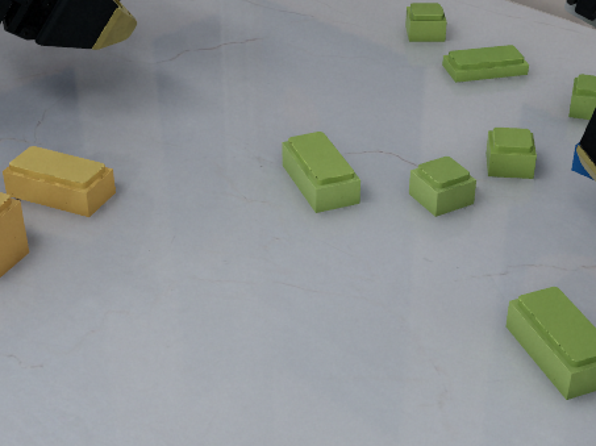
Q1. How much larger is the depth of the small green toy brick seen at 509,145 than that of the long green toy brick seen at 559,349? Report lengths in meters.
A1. 0.168

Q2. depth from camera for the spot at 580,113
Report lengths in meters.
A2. 0.797

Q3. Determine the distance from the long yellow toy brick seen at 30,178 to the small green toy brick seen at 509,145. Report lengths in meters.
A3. 0.320

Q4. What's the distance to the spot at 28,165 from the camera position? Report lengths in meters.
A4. 0.700

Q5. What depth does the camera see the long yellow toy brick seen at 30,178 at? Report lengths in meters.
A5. 0.696

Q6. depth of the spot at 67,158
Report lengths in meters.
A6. 0.707

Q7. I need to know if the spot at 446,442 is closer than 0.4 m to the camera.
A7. no

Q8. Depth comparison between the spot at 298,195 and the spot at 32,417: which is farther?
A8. spot at 298,195

